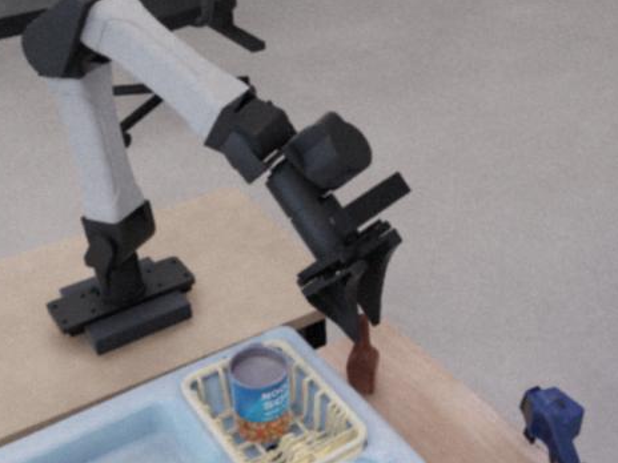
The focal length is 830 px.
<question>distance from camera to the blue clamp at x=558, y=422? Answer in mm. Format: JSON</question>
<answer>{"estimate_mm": 852}</answer>
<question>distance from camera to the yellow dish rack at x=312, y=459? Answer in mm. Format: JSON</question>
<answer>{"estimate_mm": 806}</answer>
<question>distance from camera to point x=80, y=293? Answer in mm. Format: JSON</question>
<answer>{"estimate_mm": 1163}</answer>
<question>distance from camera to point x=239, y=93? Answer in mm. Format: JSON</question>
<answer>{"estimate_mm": 899}</answer>
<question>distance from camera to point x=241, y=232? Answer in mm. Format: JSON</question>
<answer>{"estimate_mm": 1348}</answer>
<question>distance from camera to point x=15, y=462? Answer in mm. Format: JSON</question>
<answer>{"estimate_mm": 816}</answer>
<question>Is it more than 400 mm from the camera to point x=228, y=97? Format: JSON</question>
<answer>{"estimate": true}</answer>
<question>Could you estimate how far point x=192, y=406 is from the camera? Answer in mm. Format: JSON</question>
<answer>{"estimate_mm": 864}</answer>
